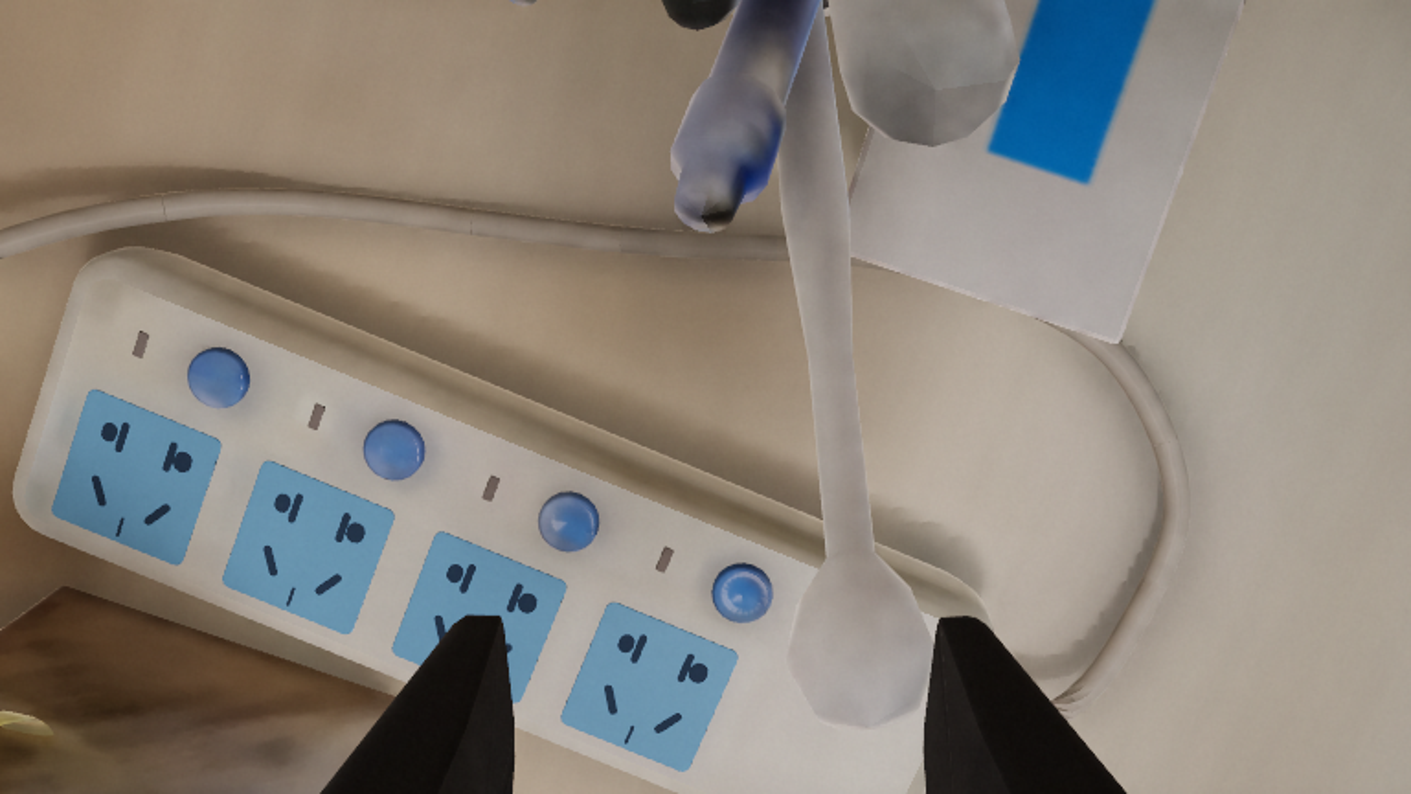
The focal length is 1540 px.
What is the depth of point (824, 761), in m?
0.35
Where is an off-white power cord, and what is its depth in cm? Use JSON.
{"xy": [263, 197], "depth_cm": 35.6}
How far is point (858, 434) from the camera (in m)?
0.19
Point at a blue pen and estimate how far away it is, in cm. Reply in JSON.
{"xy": [732, 170], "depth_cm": 19.2}
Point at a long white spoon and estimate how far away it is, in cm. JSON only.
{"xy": [866, 668], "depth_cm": 16.4}
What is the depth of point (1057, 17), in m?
0.25
